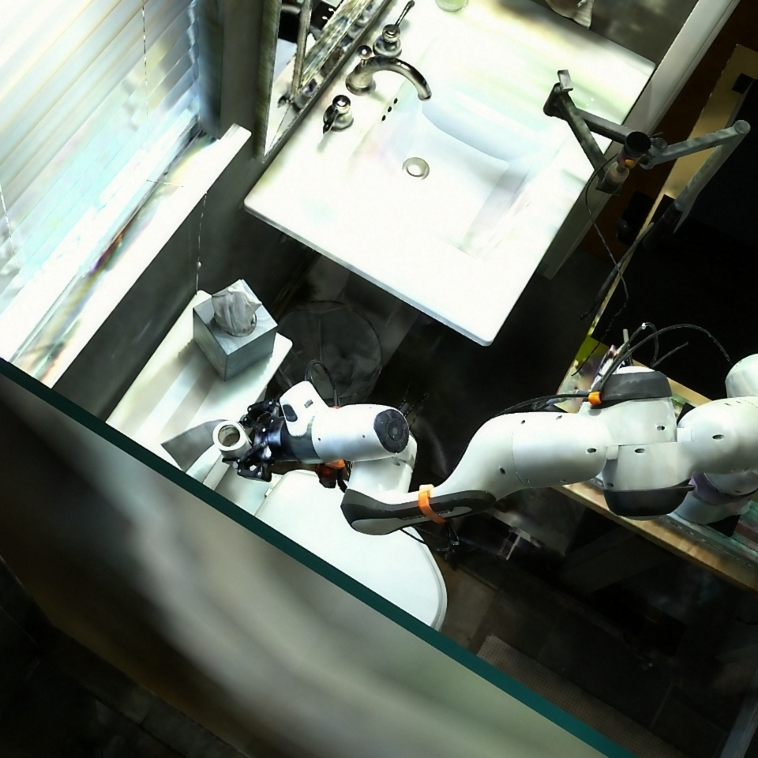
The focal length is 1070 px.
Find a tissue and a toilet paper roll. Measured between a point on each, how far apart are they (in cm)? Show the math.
Tissue: pixel (229, 317), depth ≈ 189.6 cm
Toilet paper roll: pixel (229, 431), depth ≈ 185.9 cm
Offset in the image plane ≈ 20.1 cm
Depth offset = 189.6 - 185.9 = 3.7 cm
Total distance = sqrt(offset in the image plane^2 + depth offset^2) = sqrt(20.1^2 + 3.7^2) = 20.4 cm
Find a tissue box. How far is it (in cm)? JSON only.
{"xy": [225, 354], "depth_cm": 191.7}
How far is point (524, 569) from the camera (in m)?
2.56
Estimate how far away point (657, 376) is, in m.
1.50
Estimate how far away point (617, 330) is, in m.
2.16
